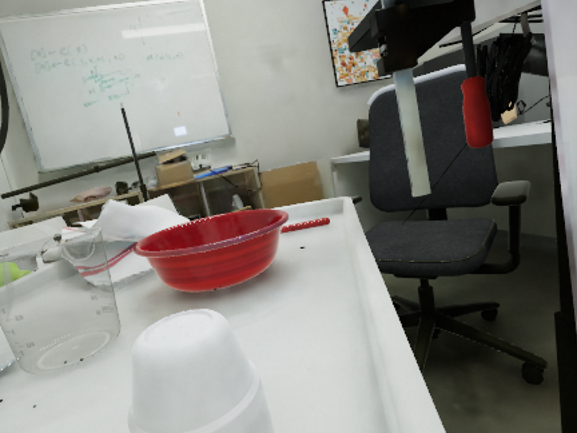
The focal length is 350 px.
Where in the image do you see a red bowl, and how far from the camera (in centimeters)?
(231,241), 28.9 centimeters

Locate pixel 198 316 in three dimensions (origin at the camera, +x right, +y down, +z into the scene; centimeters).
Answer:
(-2.7, 2.9, 10.1)

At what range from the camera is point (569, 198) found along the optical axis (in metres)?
0.20

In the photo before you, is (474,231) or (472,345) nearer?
(474,231)

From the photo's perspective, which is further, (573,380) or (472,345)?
(472,345)

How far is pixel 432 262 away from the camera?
1.12 m

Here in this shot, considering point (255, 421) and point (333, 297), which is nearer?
point (255, 421)

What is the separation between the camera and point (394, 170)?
1513 millimetres

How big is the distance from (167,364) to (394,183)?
152.2cm

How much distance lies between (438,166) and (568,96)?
131.7 centimetres

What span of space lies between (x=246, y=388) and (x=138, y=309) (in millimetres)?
262

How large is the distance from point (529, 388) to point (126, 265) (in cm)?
126.4

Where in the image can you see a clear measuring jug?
(74,321)

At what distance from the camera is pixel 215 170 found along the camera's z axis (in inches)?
80.94

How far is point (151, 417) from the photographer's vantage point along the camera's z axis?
8.2 centimetres

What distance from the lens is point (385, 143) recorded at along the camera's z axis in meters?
1.52

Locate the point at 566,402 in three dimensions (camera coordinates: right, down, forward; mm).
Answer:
(277, 187, 370)

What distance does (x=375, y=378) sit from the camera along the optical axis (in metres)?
0.16

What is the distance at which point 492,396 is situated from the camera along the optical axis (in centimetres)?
112.0
